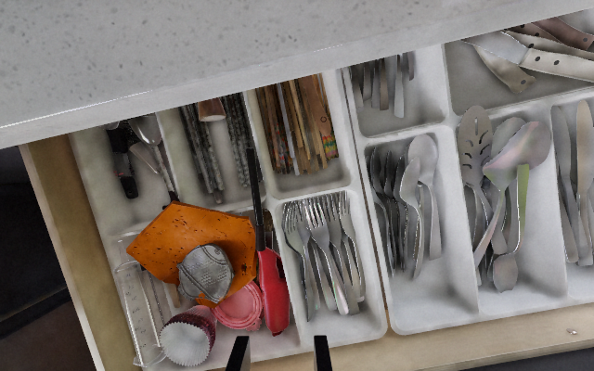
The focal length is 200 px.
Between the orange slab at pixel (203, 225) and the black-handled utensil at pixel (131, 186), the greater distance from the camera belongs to the black-handled utensil.
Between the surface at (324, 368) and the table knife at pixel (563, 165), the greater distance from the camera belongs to the table knife at pixel (563, 165).
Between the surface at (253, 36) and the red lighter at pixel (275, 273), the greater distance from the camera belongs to the red lighter at pixel (275, 273).
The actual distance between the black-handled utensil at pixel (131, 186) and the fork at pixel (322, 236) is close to 11.8 inches.
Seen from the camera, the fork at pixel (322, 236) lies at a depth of 11.7 inches.
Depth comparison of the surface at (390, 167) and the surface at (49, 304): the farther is the surface at (49, 304).
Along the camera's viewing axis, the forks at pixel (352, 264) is 12.2 inches out.
